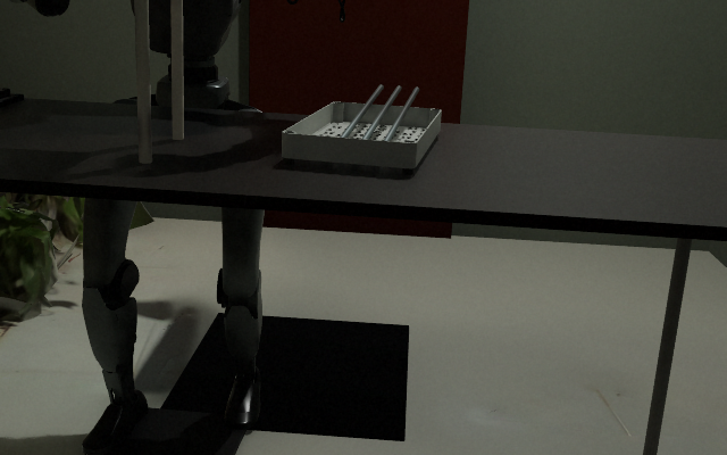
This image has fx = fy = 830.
1. Looking at this photo, would you say the grey rod @ <389, 135> is nearer to the camera than the surface at <327, 323>?
a: Yes
b: No
a
2. Which is at less depth: the white shelf rack @ <141, 27> or the surface at <329, 44>?
a: the surface at <329, 44>
b: the white shelf rack @ <141, 27>
b
3. how far away is the surface at <390, 340> from the camera in this shot
a: 1.4 m
b: 2.3 m
b
4. Give me the depth of the surface at <111, 267>.
a: 1.6 m
b: 2.5 m
c: 3.8 m
a
5. Please tell me the depth of the surface at <116, 232> as seen from the camera.
a: 1.6 m
b: 0.8 m
c: 2.9 m
a
6. How far is the surface at <116, 189> from where the picture was taken?
a: 0.4 m
b: 1.0 m
c: 0.6 m
d: 1.4 m
b
